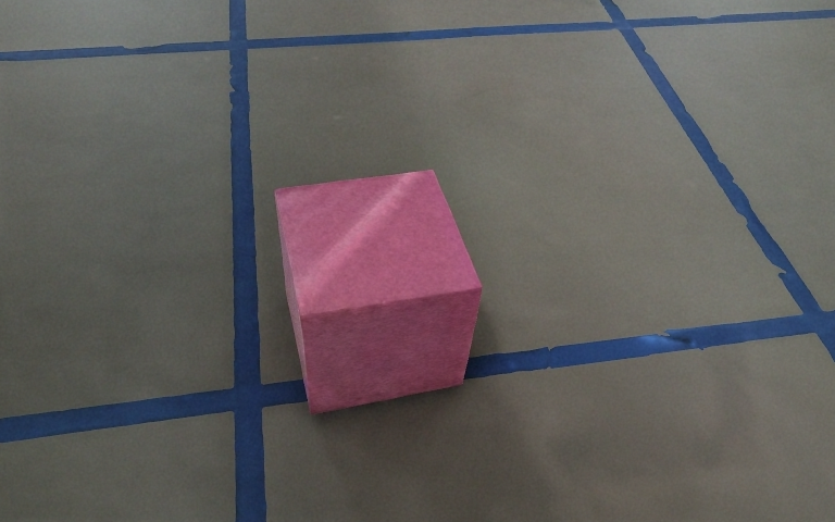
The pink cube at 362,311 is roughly 3 in across.
